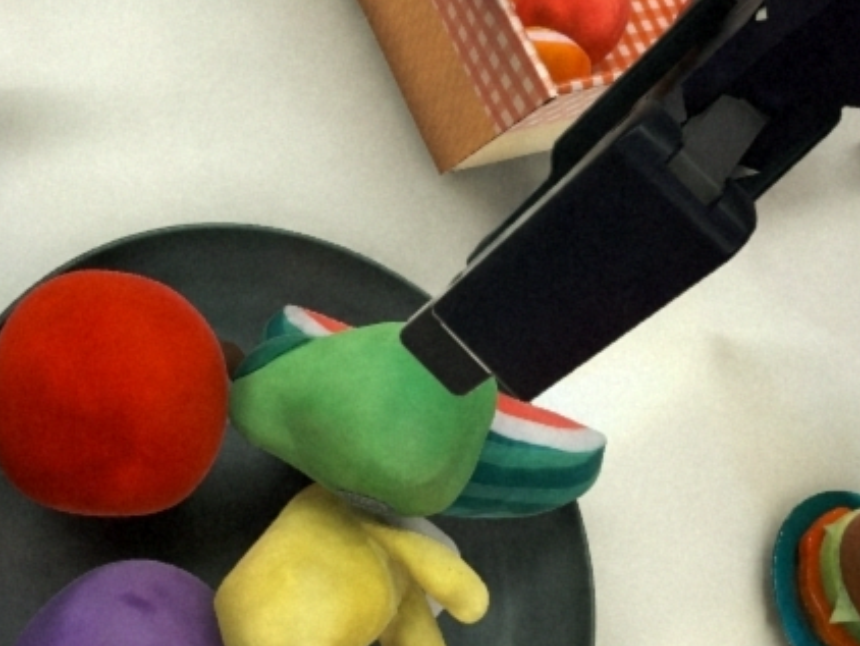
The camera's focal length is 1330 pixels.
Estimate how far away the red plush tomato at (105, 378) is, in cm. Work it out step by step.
Physical size ≈ 7.8 cm
Edges: (105, 271), (105, 515)
Size in pixels = 515 - 271 = 244 px
Distance = focal length * physical size / size in pixels = 1330 * 7.8 / 244 = 42.5 cm
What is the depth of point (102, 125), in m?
0.519
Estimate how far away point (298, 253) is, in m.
0.499
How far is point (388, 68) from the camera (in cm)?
58.3
